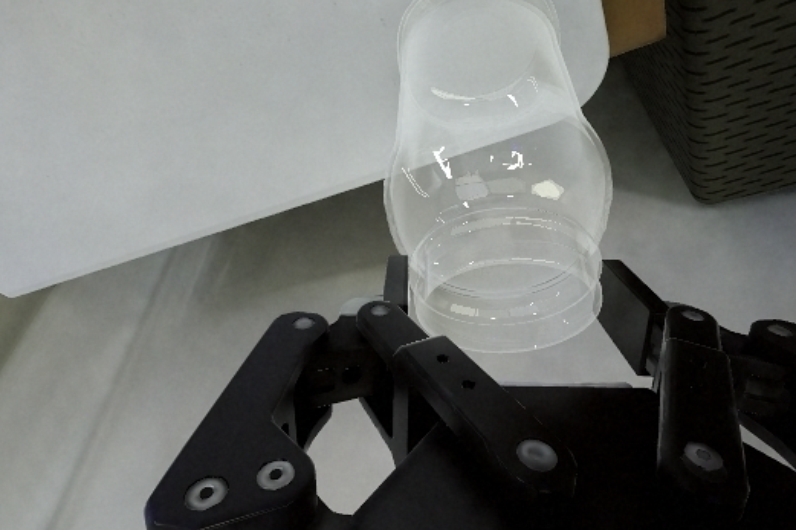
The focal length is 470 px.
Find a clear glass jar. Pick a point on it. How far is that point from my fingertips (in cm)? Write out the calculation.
Where the fingertips would meet: pixel (500, 272), depth ≈ 17.3 cm
Clear glass jar: pixel (503, 242), depth ≈ 13.3 cm
Ahead = object depth - fingertip depth = 13.3 - 17.3 = -4.0 cm
Right of the fingertips ≈ -0.6 cm
Down from the fingertips ≈ -1.4 cm
Distance = √(ahead² + right² + down²) = √((-4.0)² + (-0.6)² + (-1.4)²) = 4.3 cm
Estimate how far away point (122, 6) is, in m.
0.256
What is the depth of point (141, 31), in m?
0.267
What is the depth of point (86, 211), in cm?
38.3
